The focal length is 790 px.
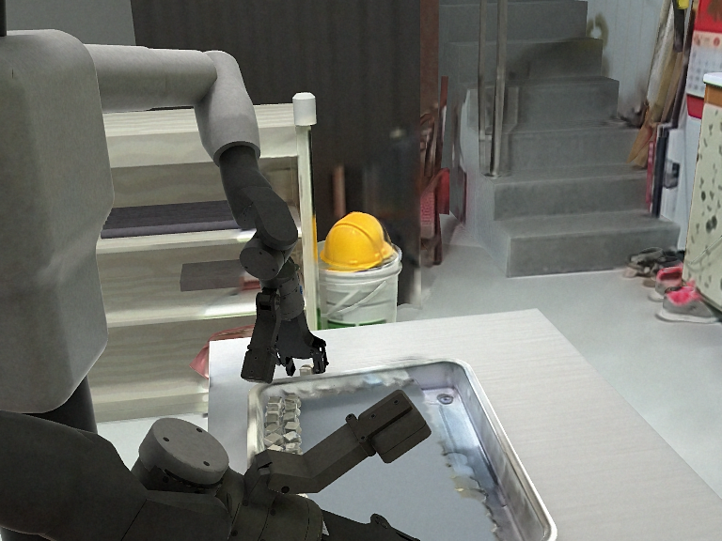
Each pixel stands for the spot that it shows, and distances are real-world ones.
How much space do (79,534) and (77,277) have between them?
44.1cm

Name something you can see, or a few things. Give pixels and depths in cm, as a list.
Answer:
- yellow helmet [365, 249]: 253.1 cm

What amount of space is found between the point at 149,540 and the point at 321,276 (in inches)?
79.06

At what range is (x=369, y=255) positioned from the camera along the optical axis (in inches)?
99.88

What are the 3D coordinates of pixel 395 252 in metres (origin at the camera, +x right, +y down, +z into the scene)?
(0.114, -0.061, 2.636)

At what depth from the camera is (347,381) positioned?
4.008ft

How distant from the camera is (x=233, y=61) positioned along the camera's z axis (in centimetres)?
126.4

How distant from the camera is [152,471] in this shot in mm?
525

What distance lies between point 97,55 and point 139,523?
71.3cm

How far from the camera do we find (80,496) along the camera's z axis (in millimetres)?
470

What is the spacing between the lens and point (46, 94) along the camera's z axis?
75.1cm

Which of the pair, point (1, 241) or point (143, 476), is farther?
point (1, 241)

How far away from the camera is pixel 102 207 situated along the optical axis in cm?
89.1

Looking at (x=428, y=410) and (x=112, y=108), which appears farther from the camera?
(x=428, y=410)

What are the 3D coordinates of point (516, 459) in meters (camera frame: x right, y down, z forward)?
(0.195, 0.237, 0.992)

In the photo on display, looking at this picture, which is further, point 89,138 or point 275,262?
point 275,262

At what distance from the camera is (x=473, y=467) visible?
1057 mm

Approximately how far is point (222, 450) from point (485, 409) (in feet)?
1.981
